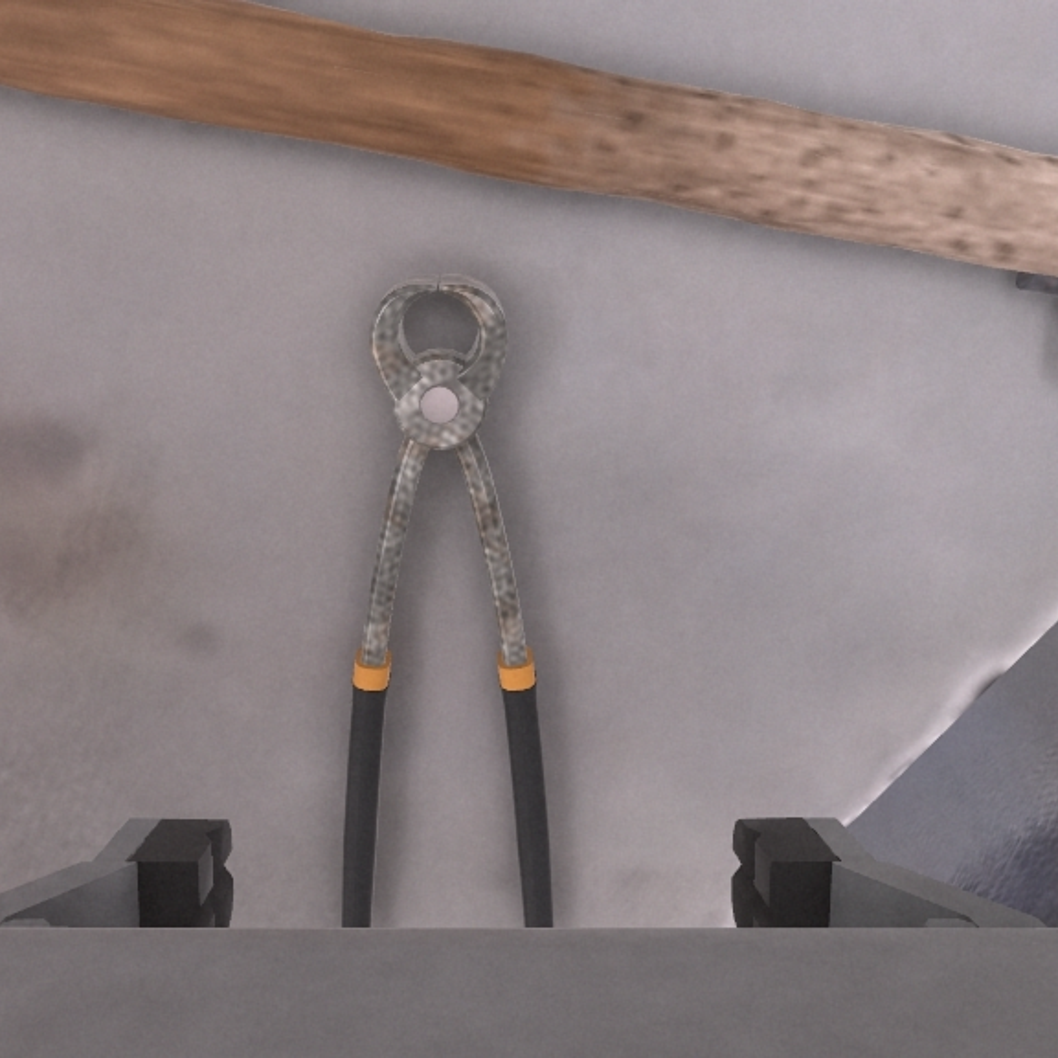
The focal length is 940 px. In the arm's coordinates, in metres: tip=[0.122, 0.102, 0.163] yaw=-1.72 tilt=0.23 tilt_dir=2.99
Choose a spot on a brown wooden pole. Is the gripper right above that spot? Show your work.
Brown wooden pole: at (54, 52)
Where the gripper would land: (476, 580)
Error right in the picture ≈ -0.084 m
Error up in the picture ≈ 0.124 m
Picture right, in the arm's axes = (cos(yaw), sin(yaw)) = (cos(-1.72), sin(-1.72)) = (-0.149, -0.989)
Picture up, in the arm's axes = (-sin(yaw), cos(yaw)) = (0.989, -0.149)
Move = error right × picture right + error up × picture up = -0.084 × (-0.149, -0.989) + 0.124 × (0.989, -0.149) = (0.135, 0.065) m
Target = tip + move = (0.122, 0.102) + (0.135, 0.065) = (0.257, 0.167) m
Distance to move = √(0.135² + 0.065²) = 0.150 m
Lined up (within 0.02 m)? 0.150 ≥ 0.02, so no
